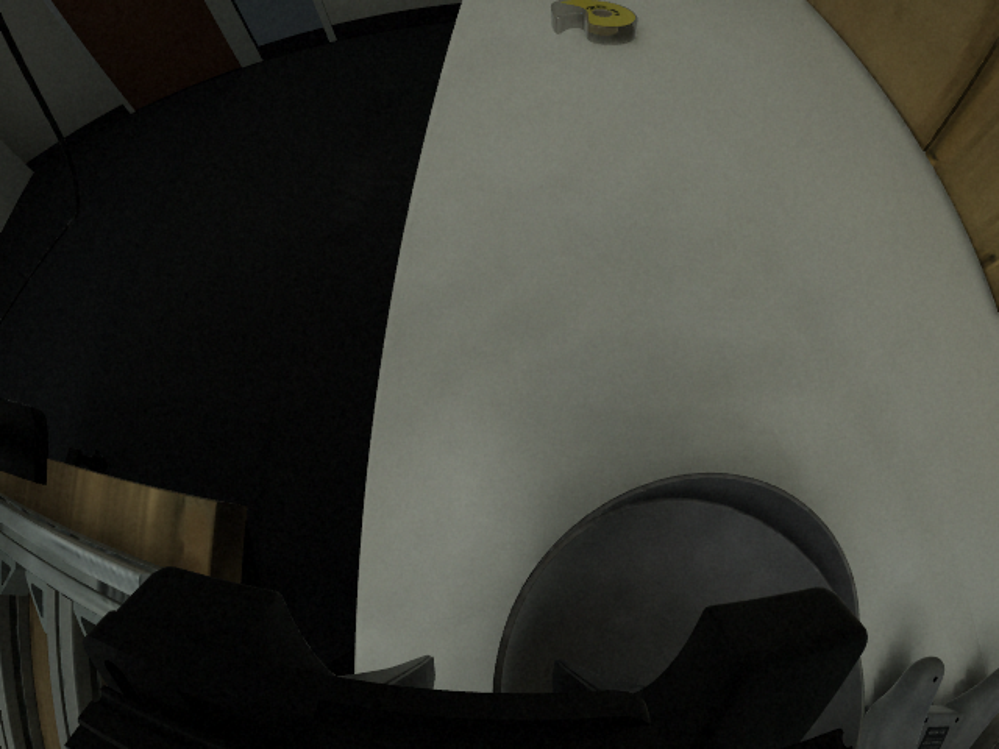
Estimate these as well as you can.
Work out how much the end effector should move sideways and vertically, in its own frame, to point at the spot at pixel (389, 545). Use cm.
6.3 to the left, then 2.5 down
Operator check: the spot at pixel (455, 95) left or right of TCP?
left
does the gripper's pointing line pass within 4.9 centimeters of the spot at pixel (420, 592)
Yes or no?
No.
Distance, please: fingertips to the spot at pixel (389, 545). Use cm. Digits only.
12.6
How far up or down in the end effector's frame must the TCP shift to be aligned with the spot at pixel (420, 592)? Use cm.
4.6 down
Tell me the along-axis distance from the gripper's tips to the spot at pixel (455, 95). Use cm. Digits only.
31.3
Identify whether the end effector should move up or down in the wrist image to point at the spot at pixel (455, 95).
up
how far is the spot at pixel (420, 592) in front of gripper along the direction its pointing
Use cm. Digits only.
9.1
